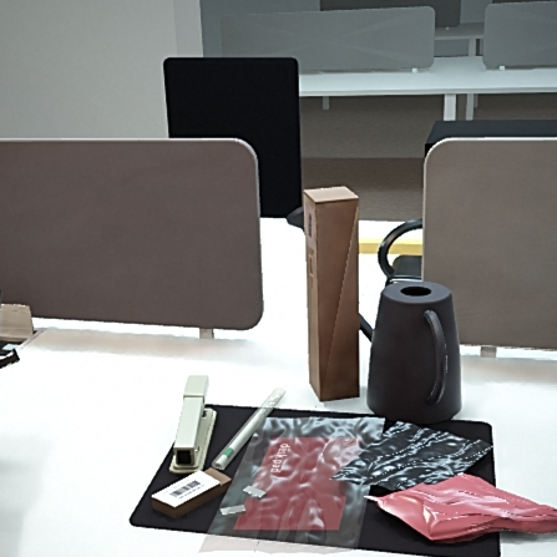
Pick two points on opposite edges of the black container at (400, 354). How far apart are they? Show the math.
True span ≈ 11.7 cm
Opposite edges: (368, 357), (459, 349)
Span in the image = √((459 - 368)² + (357 - 349)²) = 91 px
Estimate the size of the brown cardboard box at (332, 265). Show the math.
True span ≈ 29.4 cm
Opposite edges: (331, 188), (334, 399)
Span in the image = √((334 - 331)² + (399 - 188)²) = 211 px
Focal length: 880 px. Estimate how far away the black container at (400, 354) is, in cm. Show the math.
Depth = focal length × true span / span in the image = 880 × 11.7 / 91 = 113.1 cm
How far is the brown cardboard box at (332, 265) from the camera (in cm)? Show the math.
Depth = focal length × true span / span in the image = 880 × 29.4 / 211 = 122.6 cm
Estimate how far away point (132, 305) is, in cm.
146.8
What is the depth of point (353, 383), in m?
1.217
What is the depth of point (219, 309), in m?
1.423
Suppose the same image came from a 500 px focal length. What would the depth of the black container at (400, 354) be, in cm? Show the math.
Depth = focal length × true span / span in the image = 500 × 11.7 / 91 = 64.3 cm
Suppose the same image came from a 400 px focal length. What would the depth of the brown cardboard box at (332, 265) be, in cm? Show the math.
Depth = focal length × true span / span in the image = 400 × 29.4 / 211 = 55.7 cm
